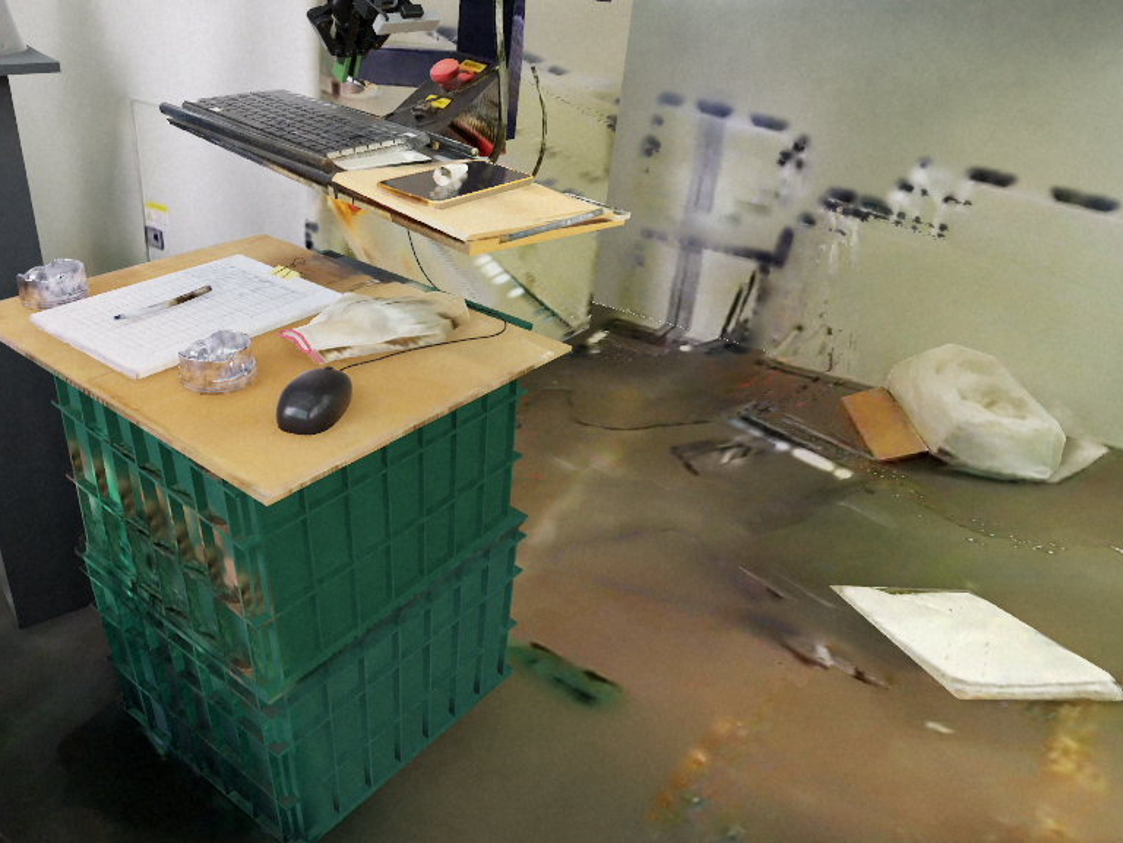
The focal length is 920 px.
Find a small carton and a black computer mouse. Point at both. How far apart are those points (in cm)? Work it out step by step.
Small carton: pixel (888, 432), depth ≈ 211.6 cm
Black computer mouse: pixel (309, 414), depth ≈ 86.9 cm
Offset across the image ≈ 111.1 cm
Depth offset = 211.6 - 86.9 = 124.7 cm
Straight-line distance = √(offset across the image² + depth offset²) = √(111.1² + 124.7²) = 167.0 cm
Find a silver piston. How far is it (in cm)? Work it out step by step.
Pixel: (73, 287)
Opposite edges: (19, 293), (84, 275)
Span in pixels = √((84 - 19)² + (293 - 275)²) = 67 px
True span ≈ 7.7 cm
Distance = focal length × true span / span in pixels = 920 × 7.7 / 67 = 105.7 cm
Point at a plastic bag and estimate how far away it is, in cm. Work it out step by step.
Pixel: (967, 403)
Opposite edges: (916, 354), (1034, 478)
Span in pixels = √((1034 - 916)² + (478 - 354)²) = 171 px
True span ≈ 36.4 cm
Distance = focal length × true span / span in pixels = 920 × 36.4 / 171 = 195.8 cm
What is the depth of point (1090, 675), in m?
1.483
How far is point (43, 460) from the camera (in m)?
1.378
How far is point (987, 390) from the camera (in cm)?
200.7
